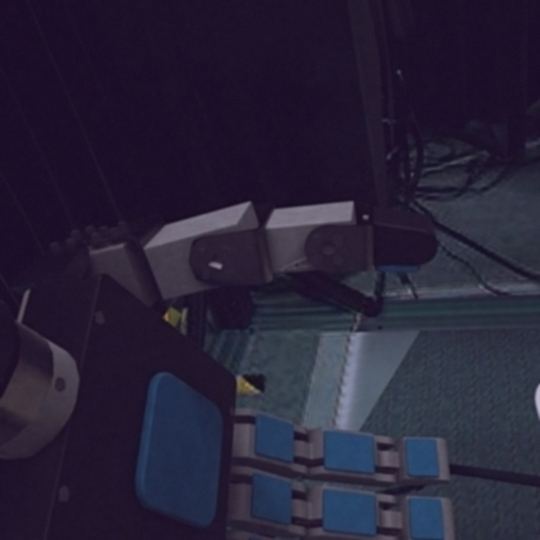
**Work out how far point (174, 97) is from the camera's viewpoint. Measure in centimeters.**
124.0 centimeters

**Give me the direct distance from point (89, 432) to point (266, 461). Measure in centimeters.**
14.7 centimeters

**How much larger is the depth of point (96, 41) than that of point (266, 461) in centimeters?**
109.8 centimeters

**Say whether point (150, 80) is located less than 64 centimeters from the camera that shot this.**
nope

